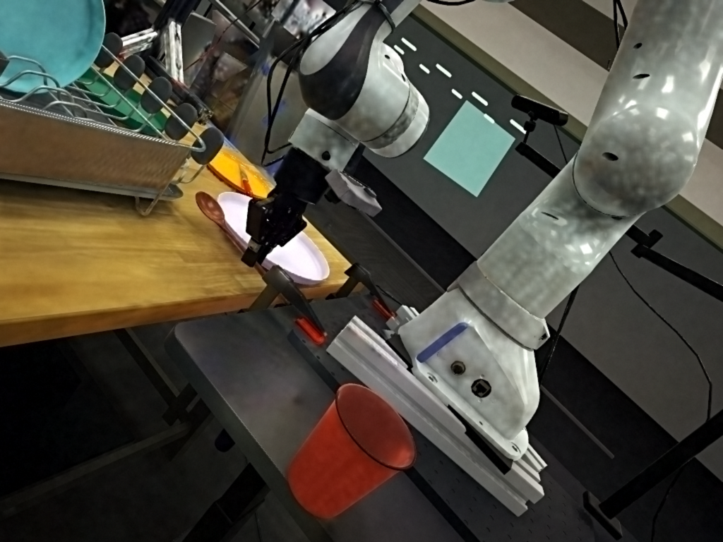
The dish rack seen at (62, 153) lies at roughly 47.2 centimeters from the camera.
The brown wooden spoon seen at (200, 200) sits 73.4 centimeters from the camera.
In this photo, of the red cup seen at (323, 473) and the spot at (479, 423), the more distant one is the spot at (479, 423).
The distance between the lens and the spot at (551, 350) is 80.0 centimeters.
